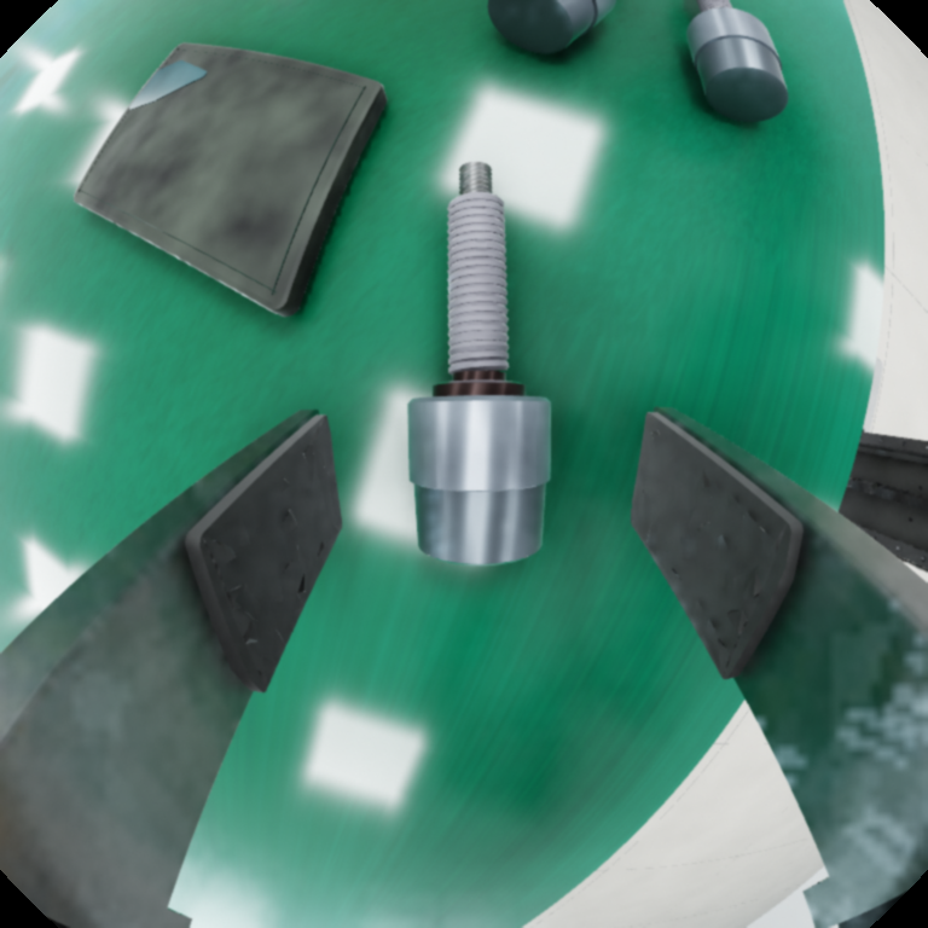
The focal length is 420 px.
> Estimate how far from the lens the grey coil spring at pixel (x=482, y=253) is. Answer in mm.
84 millimetres
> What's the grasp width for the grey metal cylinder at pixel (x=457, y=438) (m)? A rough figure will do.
0.03 metres
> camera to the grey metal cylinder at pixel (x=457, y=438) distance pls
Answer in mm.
80 millimetres
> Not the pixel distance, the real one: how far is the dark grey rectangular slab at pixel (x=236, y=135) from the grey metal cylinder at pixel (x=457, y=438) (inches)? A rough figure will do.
5 inches
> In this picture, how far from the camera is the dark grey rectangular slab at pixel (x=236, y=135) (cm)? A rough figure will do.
9 centimetres
